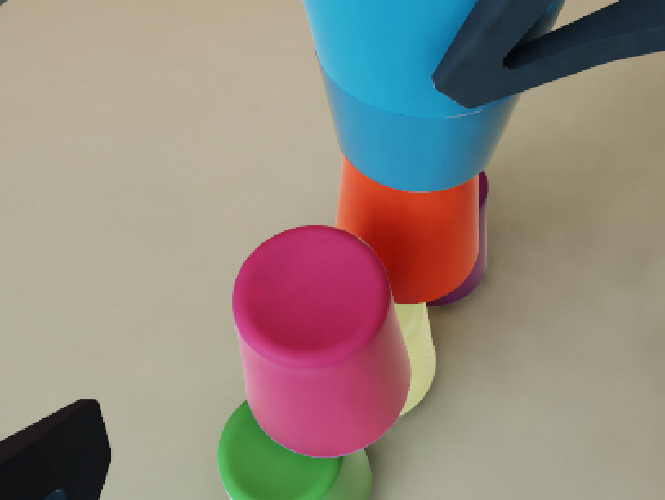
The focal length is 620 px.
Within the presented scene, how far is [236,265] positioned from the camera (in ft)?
1.39

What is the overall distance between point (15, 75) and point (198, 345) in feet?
1.00

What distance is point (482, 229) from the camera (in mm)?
357

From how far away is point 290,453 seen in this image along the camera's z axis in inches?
10.80

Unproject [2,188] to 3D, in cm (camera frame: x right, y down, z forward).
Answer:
(-24.0, -4.5, 47.2)

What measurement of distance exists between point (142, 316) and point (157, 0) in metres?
0.32

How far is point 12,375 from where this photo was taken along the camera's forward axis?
1.302 ft

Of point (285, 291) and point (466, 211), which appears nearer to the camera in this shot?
point (285, 291)

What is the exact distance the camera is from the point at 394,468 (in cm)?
35.0

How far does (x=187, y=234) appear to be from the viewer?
17.29 inches

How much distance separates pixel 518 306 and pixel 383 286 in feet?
0.67

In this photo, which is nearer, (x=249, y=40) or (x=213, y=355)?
(x=213, y=355)

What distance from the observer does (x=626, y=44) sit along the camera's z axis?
127 millimetres

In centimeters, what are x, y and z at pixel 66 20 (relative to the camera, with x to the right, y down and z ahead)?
(-23.6, -20.5, 56.4)

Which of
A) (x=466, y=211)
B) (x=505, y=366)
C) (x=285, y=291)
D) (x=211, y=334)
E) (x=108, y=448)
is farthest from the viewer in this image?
(x=211, y=334)

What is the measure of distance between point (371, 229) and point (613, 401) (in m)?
0.20

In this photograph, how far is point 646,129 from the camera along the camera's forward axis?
0.46 metres
